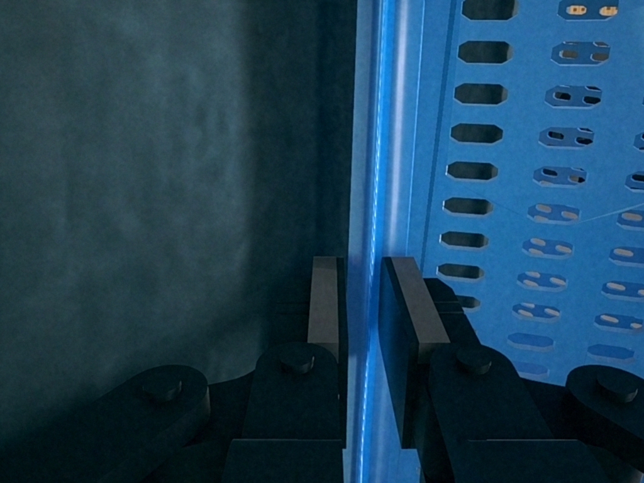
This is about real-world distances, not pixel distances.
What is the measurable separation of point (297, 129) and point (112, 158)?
5.4cm

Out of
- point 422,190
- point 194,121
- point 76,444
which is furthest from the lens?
point 422,190

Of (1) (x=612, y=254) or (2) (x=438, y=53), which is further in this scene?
(1) (x=612, y=254)

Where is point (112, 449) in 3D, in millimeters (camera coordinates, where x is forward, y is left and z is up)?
(62, 25, -25)

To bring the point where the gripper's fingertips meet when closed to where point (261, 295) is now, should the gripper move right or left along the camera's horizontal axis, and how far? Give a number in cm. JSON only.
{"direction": "left", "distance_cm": 2.3}

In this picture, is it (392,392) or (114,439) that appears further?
(392,392)

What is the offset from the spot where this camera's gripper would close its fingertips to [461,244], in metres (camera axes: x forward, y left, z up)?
(0.198, -0.074, 0.013)

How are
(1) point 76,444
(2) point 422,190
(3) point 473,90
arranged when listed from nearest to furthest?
(1) point 76,444 < (2) point 422,190 < (3) point 473,90

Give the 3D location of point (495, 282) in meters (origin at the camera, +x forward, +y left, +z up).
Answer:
(0.117, -0.038, -0.009)

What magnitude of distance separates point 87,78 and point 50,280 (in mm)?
29

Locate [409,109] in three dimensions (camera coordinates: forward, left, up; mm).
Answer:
(108, -18, 27)

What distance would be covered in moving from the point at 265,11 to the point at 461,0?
0.038 m

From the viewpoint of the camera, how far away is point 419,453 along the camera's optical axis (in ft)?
0.281

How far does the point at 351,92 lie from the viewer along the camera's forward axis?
147 millimetres

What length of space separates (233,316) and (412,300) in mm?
41

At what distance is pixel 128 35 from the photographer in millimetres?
78

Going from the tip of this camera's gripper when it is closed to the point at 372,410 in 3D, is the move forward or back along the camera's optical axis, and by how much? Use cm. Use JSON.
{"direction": "forward", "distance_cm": 2.2}

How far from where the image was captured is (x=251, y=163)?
4.38 inches

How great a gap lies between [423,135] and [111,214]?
64mm

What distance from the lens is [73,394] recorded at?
81 millimetres

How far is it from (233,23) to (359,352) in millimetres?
71

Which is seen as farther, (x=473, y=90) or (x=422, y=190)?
(x=473, y=90)

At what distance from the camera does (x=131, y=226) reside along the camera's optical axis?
0.085 meters

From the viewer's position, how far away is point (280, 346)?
8.2 centimetres

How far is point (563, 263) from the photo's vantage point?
0.365 feet

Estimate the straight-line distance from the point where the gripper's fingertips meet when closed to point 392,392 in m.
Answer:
0.020

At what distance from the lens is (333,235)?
15.4cm
